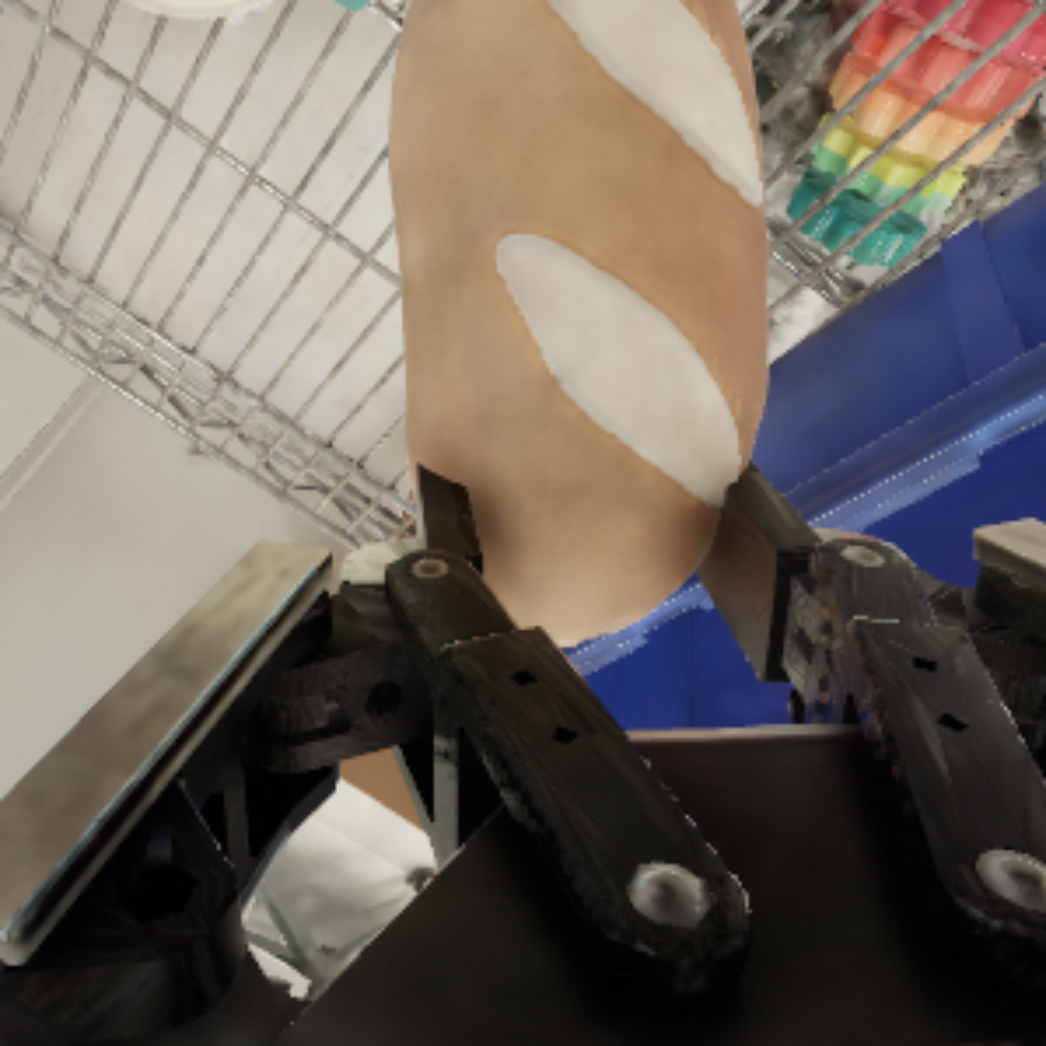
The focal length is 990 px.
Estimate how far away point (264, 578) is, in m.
0.115
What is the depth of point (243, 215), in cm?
128.8
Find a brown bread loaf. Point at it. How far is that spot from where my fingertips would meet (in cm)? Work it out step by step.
Where the fingertips would meet: at (574, 503), depth ~ 17.2 cm
Brown bread loaf: at (655, 327), depth ~ 14.4 cm
Forward = object depth - fingertip depth = 14.4 - 17.2 = -2.8 cm
Right of the fingertips ~ 0.7 cm
Down from the fingertips ~ -2.8 cm
Straight-line distance = sqrt(forward**2 + right**2 + down**2) = sqrt((-2.8)**2 + 0.7**2 + (-2.8)**2) = 4.0 cm
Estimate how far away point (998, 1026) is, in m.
0.067
